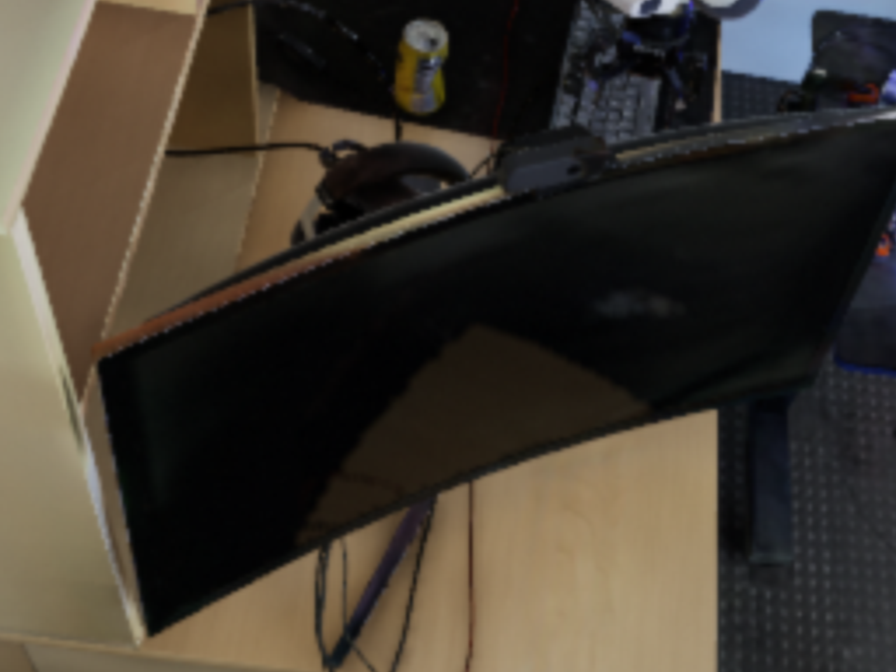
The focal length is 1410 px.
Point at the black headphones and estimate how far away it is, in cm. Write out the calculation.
Position in the image: (386, 162)
Edges: (304, 206), (447, 152)
Size in the image = √((447 - 304)² + (206 - 152)²) = 153 px
True size ≈ 15.2 cm
Depth = focal length × true size / size in the image = 1410 × 15.2 / 153 = 140.1 cm
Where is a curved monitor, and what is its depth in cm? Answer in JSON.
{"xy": [750, 215], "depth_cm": 124.3}
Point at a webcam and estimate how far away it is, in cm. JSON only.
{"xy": [561, 152], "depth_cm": 107.0}
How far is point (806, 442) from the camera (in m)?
2.494
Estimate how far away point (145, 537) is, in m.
1.131
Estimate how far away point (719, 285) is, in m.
1.313
